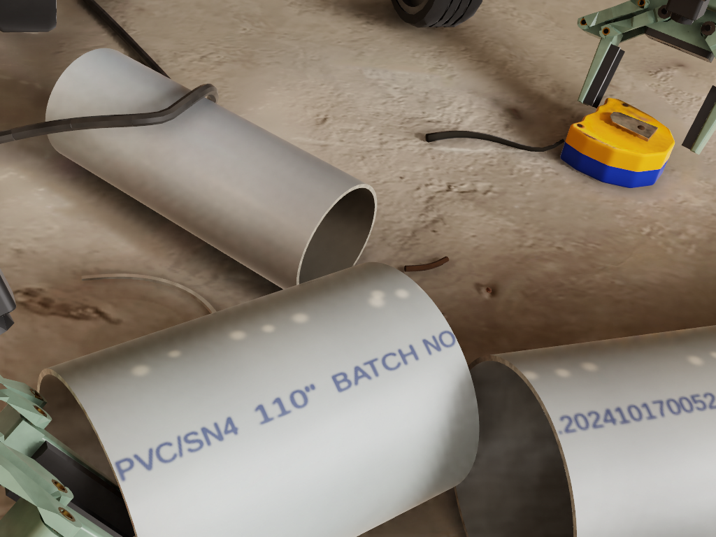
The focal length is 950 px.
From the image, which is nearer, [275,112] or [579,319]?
[579,319]

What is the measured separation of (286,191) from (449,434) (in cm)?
18.7

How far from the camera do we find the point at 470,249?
0.631 m

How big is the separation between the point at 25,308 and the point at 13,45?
0.997 ft

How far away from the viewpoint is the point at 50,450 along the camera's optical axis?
1.092ft

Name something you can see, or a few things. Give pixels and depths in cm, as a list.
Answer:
- thin curved strip [171, 283]: 55.8 cm
- yellow blue tape measure [626, 134]: 71.5 cm

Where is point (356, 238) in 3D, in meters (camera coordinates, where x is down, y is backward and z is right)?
(-0.019, -0.586, -0.001)

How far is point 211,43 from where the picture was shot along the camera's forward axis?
79.5cm

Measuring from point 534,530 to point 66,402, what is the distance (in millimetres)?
229

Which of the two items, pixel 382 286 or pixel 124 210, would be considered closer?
pixel 382 286

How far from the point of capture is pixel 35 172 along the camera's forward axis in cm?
62.5

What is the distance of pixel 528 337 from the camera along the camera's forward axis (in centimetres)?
57.3

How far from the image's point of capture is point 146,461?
0.333 meters

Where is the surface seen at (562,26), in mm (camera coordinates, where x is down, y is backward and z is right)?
(-235, -923, 199)

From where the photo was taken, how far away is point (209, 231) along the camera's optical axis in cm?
55.3

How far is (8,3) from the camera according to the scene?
26.71 inches

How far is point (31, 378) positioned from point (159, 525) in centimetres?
19.3

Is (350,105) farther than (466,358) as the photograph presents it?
Yes
